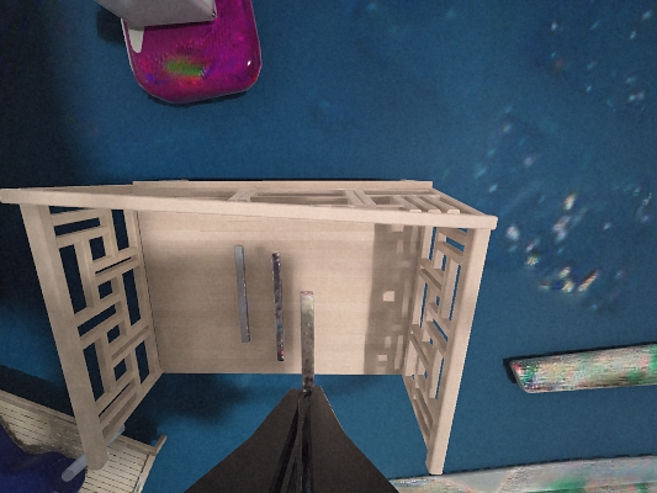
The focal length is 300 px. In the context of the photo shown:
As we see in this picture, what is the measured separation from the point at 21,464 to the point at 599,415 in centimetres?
39.3

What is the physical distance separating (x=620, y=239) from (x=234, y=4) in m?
0.259

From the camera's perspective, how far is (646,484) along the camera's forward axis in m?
0.239

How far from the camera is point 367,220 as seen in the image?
8.7 cm

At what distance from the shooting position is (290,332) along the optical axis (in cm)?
15.3

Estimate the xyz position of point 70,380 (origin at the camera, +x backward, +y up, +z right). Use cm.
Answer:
(-10.3, -4.6, -9.0)

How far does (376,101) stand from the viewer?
17.4cm

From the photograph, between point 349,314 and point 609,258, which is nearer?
point 349,314

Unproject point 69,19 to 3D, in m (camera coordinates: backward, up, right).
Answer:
(-0.163, 0.125, -0.143)

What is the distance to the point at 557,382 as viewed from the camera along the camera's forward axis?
20.7cm

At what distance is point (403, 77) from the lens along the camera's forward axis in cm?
17.1

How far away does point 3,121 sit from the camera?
17.5 centimetres

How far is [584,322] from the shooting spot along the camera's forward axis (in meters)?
0.209

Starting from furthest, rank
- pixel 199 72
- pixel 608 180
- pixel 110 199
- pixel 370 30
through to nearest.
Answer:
pixel 608 180 → pixel 370 30 → pixel 199 72 → pixel 110 199

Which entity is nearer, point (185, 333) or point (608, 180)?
point (185, 333)

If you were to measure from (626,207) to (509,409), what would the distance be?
0.158 meters

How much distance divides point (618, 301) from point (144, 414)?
34.7cm

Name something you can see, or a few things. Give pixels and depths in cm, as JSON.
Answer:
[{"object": "long stick", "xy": [279, 328], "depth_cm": 14.8}]
